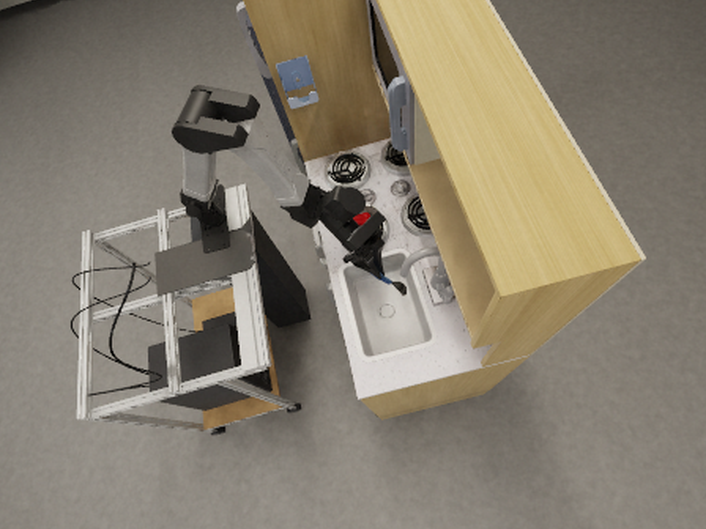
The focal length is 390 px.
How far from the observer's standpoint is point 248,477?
4.424 ft

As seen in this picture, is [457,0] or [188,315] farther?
[188,315]

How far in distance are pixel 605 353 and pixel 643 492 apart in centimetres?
44.3

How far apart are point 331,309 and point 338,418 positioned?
43.1 cm

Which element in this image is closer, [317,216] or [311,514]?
[317,216]

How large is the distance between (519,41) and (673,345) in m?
1.65

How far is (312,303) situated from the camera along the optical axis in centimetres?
162.1

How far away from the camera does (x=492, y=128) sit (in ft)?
1.74

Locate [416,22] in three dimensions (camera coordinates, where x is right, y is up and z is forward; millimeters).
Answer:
(101, 376, 646)

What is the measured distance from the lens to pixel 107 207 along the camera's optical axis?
80.19 inches

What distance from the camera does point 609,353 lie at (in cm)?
136.0

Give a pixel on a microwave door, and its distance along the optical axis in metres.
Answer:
(399, 129), 0.725 metres

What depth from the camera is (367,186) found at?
42.50 inches

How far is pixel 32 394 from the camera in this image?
5.333 ft

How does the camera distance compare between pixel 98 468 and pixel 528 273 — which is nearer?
pixel 528 273

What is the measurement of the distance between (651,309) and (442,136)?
1349mm

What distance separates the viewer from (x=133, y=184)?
2.08 metres

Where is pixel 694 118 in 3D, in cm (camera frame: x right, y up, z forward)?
(148.9, 62.2, 174.3)
